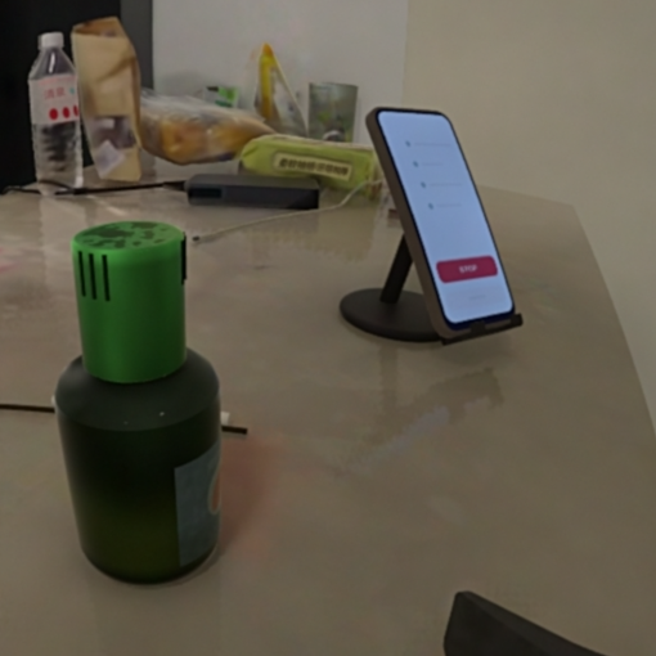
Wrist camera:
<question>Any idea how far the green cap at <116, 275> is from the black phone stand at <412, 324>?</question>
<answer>Somewhere around 31.4 cm.</answer>
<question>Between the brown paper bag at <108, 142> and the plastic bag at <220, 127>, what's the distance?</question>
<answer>approx 17.1 cm</answer>
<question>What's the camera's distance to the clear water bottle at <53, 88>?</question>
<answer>Somewhere near 75.9 cm.</answer>
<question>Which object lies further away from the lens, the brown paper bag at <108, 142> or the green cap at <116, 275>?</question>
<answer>the brown paper bag</answer>
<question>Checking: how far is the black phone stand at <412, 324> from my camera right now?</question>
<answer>It's roughly 46.9 cm from the lens.</answer>
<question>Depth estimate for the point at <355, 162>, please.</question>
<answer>81.1 cm or so.</answer>
